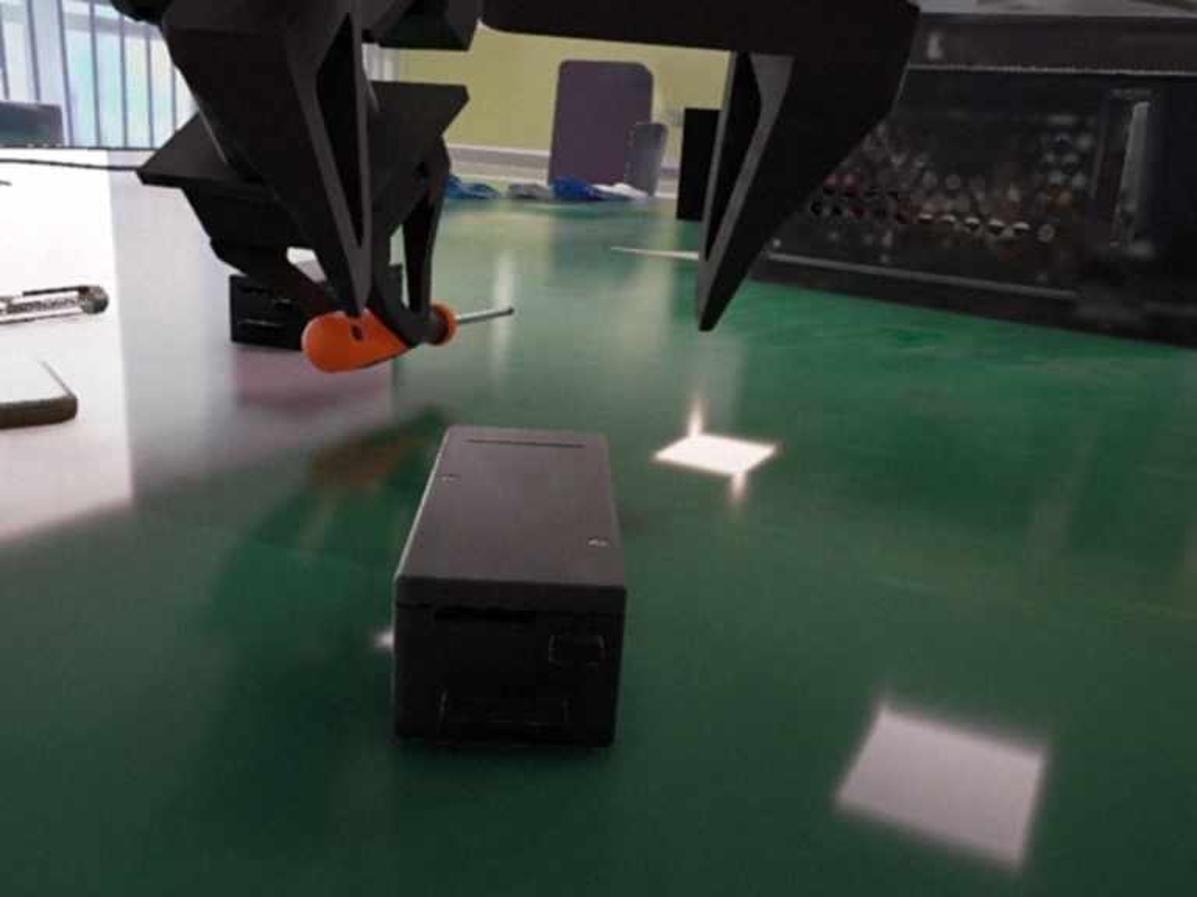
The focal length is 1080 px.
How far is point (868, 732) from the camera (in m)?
0.22
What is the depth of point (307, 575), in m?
0.27
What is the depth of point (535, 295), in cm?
73.8
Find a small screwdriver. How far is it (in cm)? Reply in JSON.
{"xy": [10, 304], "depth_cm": 52.6}
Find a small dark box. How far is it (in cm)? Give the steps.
Position in the image: (499, 689)
Opposite edges: (392, 670), (620, 679)
Size in pixels = √((620 - 392)² + (679 - 670)²) = 228 px
Physical size ≈ 4.2 cm
Distance from the camera = focal length · physical size / size in pixels = 1080 · 4.2 / 228 = 19.9 cm
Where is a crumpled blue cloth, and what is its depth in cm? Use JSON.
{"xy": [594, 193], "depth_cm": 167.1}
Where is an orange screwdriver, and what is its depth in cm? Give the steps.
Position in the image: (328, 337)
Opposite edges: (304, 351), (389, 330)
Size in pixels = √((389 - 304)² + (351 - 330)²) = 88 px
Physical size ≈ 3.6 cm
Distance from the camera = focal length · physical size / size in pixels = 1080 · 3.6 / 88 = 44.2 cm
